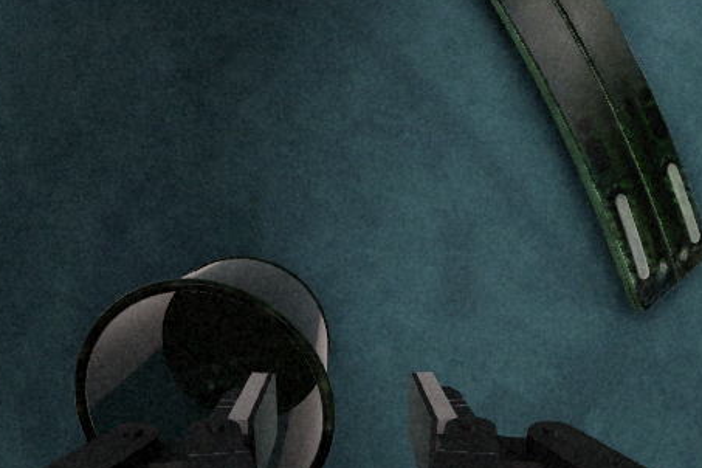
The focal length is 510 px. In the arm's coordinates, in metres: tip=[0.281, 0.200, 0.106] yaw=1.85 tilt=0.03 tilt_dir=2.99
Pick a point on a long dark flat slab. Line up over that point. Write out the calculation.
Long dark flat slab: pixel (555, 27)
Spot straight below the gripper: (339, 331)
Gap right in the picture ≈ 0.110 m
Gap up in the picture ≈ 0.151 m
Picture right, in the arm's axes = (cos(yaw), sin(yaw)) = (cos(1.85), sin(1.85)) = (-0.276, 0.961)
Picture up, in the arm's axes = (-sin(yaw), cos(yaw)) = (-0.961, -0.276)
Move = gap right × picture right + gap up × picture up = 0.110 × (-0.276, 0.961) + 0.151 × (-0.961, -0.276) = (-0.175, 0.064) m
New position = tip + move = (0.281, 0.200) + (-0.175, 0.064) = (0.106, 0.264) m
Length of the move = √((-0.175)² + 0.064²) = 0.186 m
Lined up already (within 0.02 m)? 0.186 ≥ 0.02, so no
